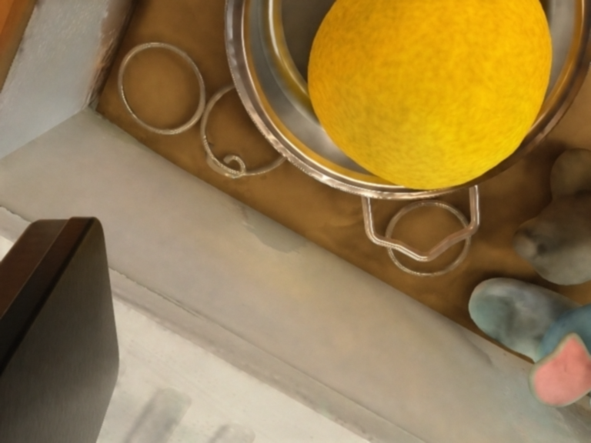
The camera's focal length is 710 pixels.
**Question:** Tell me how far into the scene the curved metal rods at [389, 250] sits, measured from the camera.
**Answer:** ~25.6 cm

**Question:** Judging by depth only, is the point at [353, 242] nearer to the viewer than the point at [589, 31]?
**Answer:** no

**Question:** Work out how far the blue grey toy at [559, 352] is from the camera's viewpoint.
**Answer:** ~21.2 cm

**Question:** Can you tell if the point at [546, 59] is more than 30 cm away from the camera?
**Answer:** no

